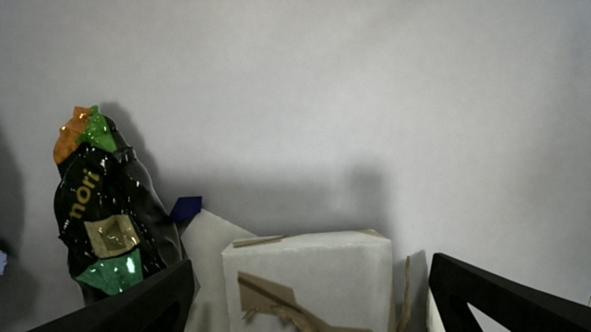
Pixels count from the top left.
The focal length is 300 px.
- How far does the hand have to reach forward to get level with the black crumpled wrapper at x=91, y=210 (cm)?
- 0.8 cm
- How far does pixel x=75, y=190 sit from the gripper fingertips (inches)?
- 3.7 in
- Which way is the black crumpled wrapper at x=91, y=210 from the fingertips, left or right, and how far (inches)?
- left: 3.3 in
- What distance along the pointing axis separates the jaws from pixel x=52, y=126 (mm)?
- 57 mm
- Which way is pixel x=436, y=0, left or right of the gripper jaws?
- right
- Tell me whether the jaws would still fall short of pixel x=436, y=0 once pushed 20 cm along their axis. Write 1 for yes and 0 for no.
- 0
